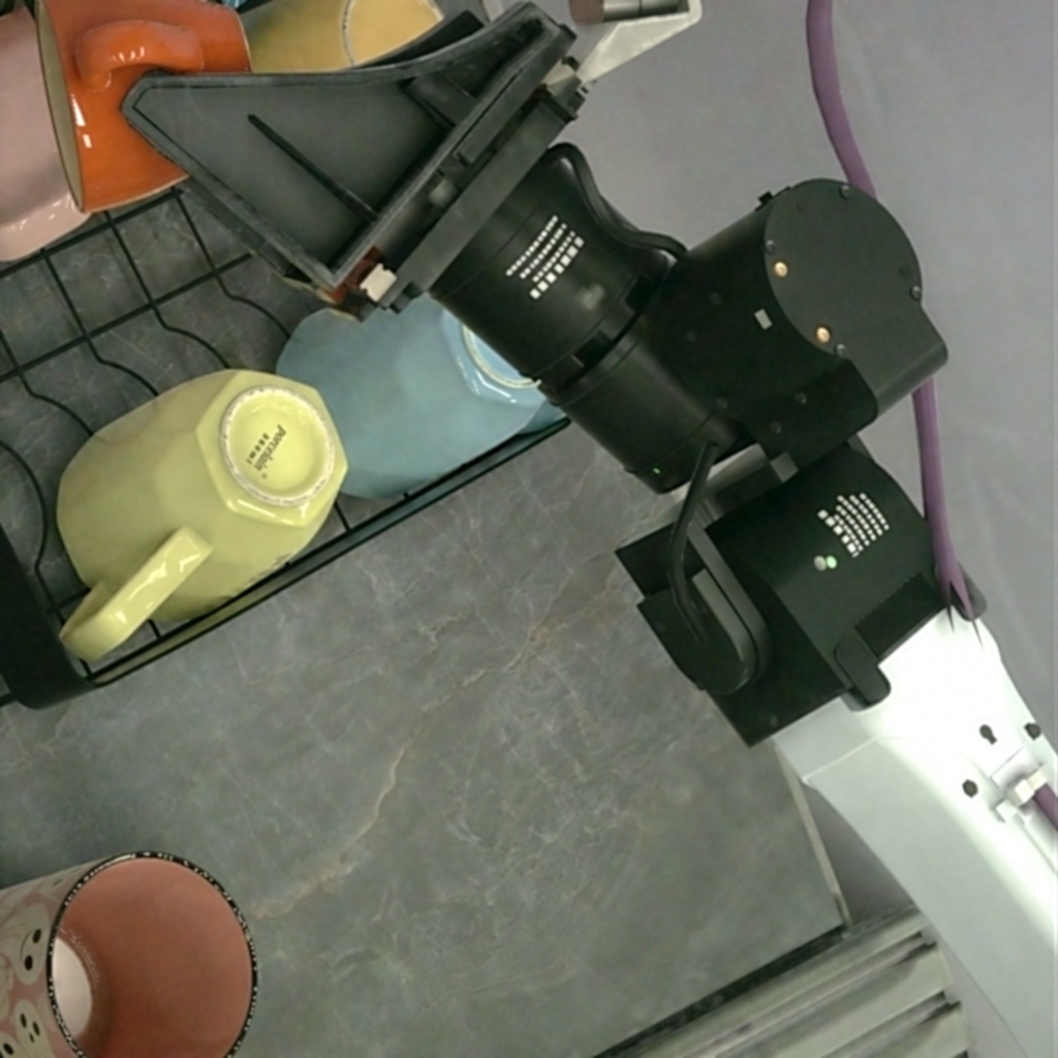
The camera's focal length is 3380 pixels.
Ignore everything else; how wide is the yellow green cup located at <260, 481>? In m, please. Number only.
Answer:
0.08
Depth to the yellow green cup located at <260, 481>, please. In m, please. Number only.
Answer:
1.26
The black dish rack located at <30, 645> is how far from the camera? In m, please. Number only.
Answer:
1.28
